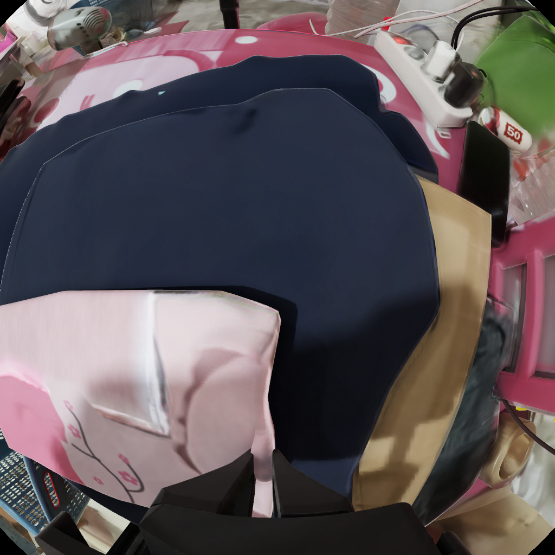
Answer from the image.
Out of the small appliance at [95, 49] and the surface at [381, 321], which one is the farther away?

The small appliance at [95, 49].

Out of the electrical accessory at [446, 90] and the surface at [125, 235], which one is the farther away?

The electrical accessory at [446, 90].

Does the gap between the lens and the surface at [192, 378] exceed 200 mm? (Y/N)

N.

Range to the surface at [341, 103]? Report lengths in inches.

Roughly 6.7 in.

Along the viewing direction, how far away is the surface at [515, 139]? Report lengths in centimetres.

Roughly 20.2 cm.

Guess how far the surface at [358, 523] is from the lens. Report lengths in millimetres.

Roughly 40 mm.

